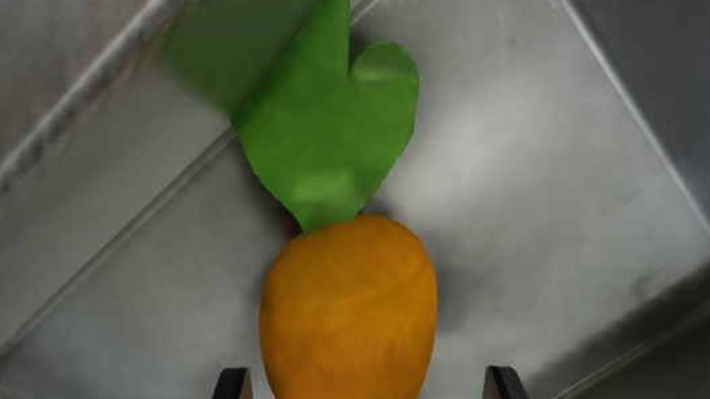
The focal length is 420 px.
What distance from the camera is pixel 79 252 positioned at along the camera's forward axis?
10.5cm

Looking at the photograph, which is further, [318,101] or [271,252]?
[271,252]

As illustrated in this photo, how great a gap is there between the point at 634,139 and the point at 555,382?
0.084 meters

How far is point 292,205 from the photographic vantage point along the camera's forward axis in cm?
10.4

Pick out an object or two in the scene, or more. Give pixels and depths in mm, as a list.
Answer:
- toy carrot (304, 147): 106 mm

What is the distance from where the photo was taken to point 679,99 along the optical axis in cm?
10.2

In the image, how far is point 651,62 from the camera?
0.100 m

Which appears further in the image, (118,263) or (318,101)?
(118,263)

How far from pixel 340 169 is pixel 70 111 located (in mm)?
68

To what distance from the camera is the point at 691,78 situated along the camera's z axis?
9.4 centimetres

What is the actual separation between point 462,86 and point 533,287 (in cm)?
6.7

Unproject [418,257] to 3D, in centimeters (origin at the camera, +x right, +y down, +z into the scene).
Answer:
(1.5, 1.4, 10.0)

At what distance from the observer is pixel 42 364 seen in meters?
0.136

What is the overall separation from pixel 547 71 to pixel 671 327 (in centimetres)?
9.6

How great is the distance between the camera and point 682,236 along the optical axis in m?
0.129

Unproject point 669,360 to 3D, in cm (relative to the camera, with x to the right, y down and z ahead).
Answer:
(9.9, 5.1, 13.5)

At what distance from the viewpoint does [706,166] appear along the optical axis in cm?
11.1

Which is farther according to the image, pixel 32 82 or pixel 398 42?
pixel 398 42
